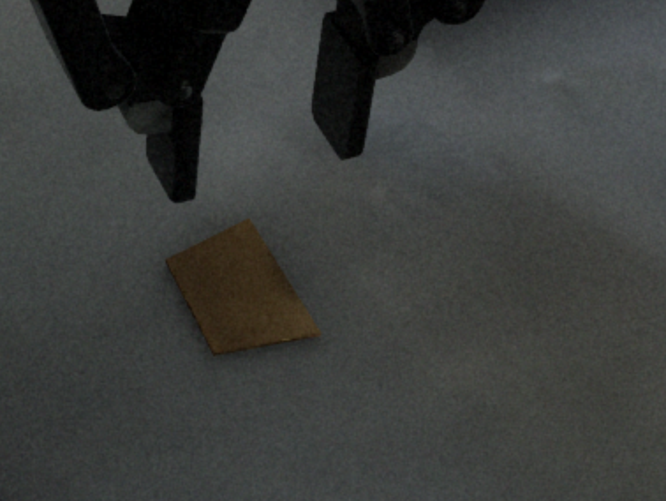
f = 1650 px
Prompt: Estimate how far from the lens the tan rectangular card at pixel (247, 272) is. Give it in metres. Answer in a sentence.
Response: I'd say 0.501 m.

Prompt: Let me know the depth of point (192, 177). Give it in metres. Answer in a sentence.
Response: Point (192, 177) sits about 0.423 m away.

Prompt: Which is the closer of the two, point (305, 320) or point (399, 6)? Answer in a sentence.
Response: It looks like point (399, 6) is nearer.

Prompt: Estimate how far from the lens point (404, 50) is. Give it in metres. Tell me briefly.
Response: Somewhere near 0.431 m.

